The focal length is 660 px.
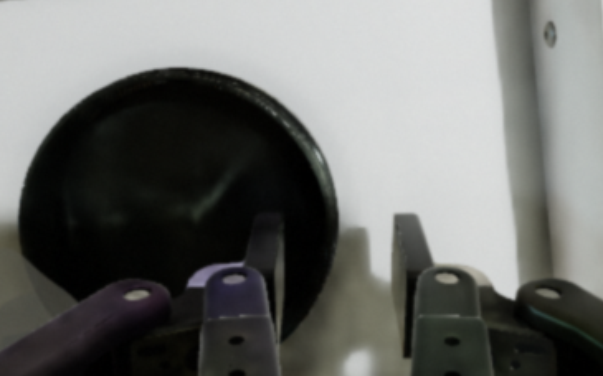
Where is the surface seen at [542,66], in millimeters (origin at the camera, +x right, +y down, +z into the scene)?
(76, -38, 204)

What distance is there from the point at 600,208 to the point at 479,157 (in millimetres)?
50

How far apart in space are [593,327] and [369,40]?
12.6cm

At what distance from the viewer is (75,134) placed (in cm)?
21.0

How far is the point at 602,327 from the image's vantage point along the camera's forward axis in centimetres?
11.2

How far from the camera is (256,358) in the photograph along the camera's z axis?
9.8 centimetres

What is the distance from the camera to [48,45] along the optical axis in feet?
0.705

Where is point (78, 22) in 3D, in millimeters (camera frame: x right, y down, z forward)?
(-70, -53, 214)

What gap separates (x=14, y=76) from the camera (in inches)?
8.54

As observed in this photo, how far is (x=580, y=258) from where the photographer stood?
7.65 inches

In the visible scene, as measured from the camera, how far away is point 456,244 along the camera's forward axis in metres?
0.222

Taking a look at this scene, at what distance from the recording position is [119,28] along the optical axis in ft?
0.701

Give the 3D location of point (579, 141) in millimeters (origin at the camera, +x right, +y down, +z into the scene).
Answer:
(78, -13, 183)

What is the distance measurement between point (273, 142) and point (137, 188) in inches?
1.84

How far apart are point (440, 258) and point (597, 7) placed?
96mm

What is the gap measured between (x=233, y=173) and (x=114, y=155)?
3.9 cm

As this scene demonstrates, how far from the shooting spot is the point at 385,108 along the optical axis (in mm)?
215
